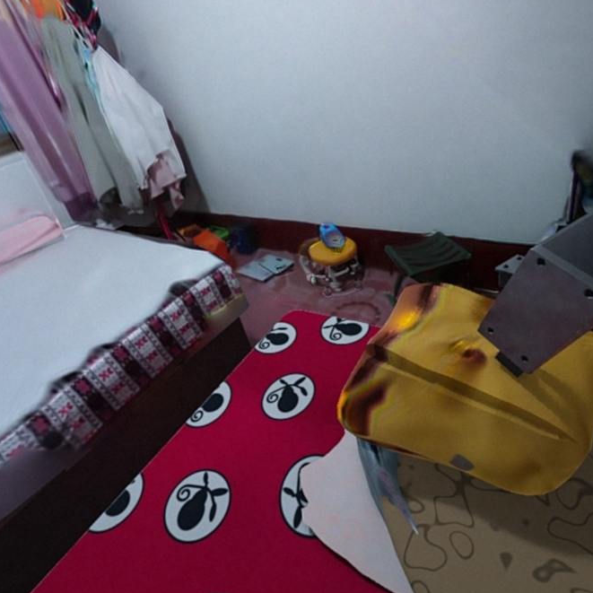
Depth to the folded yellow garment at (431, 351), please. (Unit: millimetres) Leave out the unit. Answer: 377
distance from camera to the yellow stool at (323, 254)? (Unit: millimetres) Leave out the unit. Answer: 1815
Pixel (589, 494) is how far from the camera? (Unit: millimetres) Leave out the unit. Answer: 376
closest to cam between the dark green folding stool at (425, 246) and pixel (587, 471)? Answer: pixel (587, 471)
